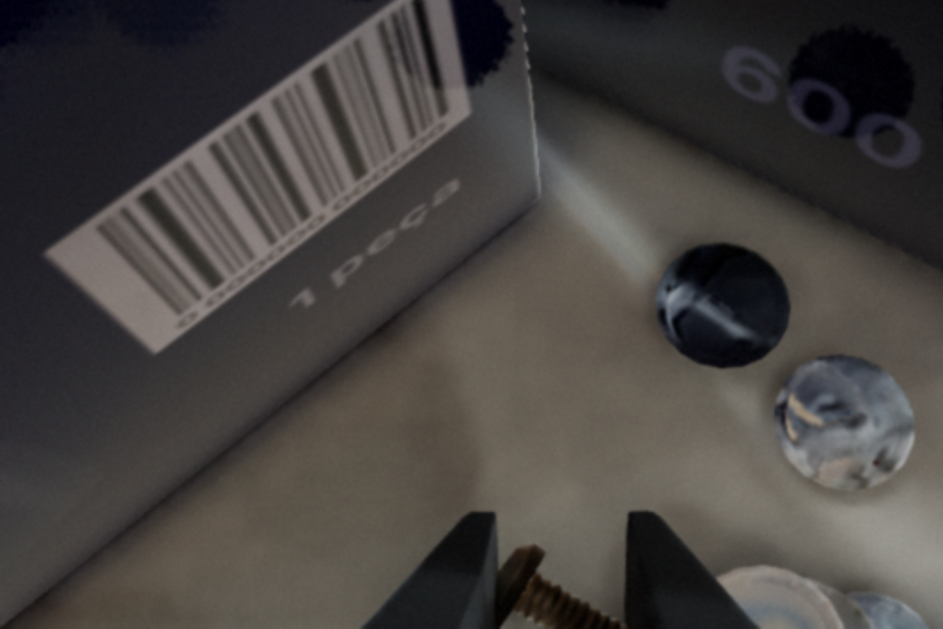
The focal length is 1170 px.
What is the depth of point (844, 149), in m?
0.166
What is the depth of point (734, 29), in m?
0.155
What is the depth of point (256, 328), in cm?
15.0
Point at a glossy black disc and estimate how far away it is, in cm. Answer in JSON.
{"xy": [729, 282], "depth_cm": 17.9}
